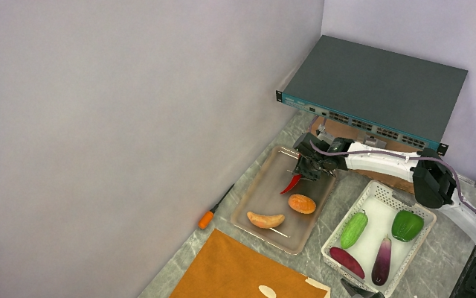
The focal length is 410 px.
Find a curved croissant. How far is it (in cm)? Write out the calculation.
Pixel: (266, 223)
Opposite edges: (249, 219), (281, 222)
Size in the image = √((281 - 249)² + (222 - 219)²) = 32 px
Physical size ≈ 9.9 cm
Depth = focal length · physical size / size in the image = 410 · 9.9 / 32 = 126.8 cm
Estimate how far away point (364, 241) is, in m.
1.22
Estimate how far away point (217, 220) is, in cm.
130.5
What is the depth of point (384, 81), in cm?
116.2
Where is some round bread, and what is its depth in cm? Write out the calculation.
Pixel: (304, 202)
Opposite edges: (289, 197), (314, 210)
Size in the image = √((314 - 289)² + (210 - 197)²) = 28 px
Physical size ≈ 8.7 cm
Depth = focal length · physical size / size in the image = 410 · 8.7 / 28 = 127.4 cm
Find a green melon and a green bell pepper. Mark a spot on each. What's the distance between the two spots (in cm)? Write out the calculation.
Green melon: pixel (355, 224), depth ≈ 120.6 cm
Green bell pepper: pixel (406, 221), depth ≈ 117.8 cm
Offset across the image ≈ 14.2 cm
Depth offset = 120.6 - 117.8 = 2.8 cm
Straight-line distance = √(offset across the image² + depth offset²) = √(14.2² + 2.8²) = 14.5 cm
